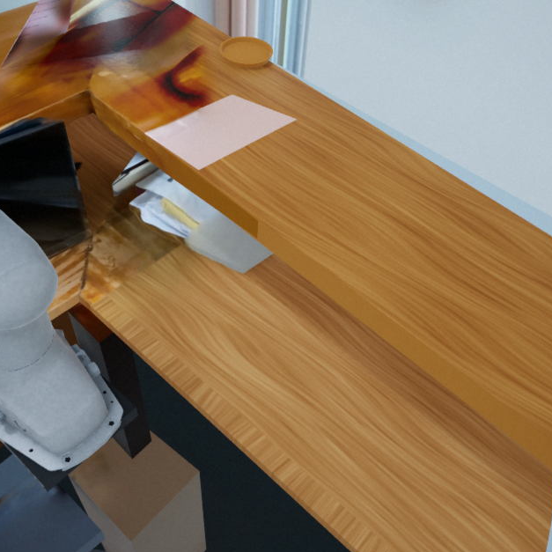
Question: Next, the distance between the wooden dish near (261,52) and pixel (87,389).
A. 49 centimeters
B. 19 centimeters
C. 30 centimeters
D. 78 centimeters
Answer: D.

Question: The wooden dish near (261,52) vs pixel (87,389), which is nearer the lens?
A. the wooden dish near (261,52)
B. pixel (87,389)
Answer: B.

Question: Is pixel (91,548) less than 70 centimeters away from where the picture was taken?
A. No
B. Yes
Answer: A.

